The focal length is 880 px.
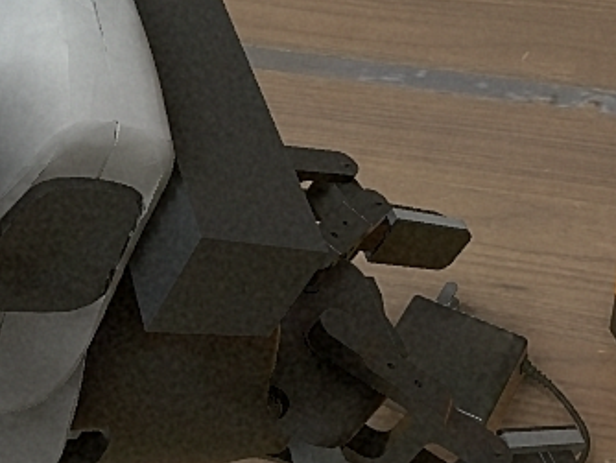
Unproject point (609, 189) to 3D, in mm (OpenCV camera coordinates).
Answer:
(158, -23, 446)

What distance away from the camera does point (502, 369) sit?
1.191ft

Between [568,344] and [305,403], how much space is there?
0.208 m

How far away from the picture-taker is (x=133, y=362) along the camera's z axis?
19.7cm

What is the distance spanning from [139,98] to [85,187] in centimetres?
1.7

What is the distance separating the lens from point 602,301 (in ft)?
1.332

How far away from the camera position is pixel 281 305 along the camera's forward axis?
0.560ft

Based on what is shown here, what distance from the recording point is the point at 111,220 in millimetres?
159

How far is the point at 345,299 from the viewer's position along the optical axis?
26.4 centimetres

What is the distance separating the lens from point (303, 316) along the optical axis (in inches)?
9.86

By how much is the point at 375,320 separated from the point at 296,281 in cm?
10.2

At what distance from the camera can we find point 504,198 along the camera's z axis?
17.90 inches

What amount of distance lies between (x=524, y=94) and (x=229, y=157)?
362mm

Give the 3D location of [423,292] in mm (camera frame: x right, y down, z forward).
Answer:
(57, 30, 429)

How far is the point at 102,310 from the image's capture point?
17.4 cm

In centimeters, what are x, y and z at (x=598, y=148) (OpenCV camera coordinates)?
(15.8, -4.6, 46.3)

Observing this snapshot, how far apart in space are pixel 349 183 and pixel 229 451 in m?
0.123
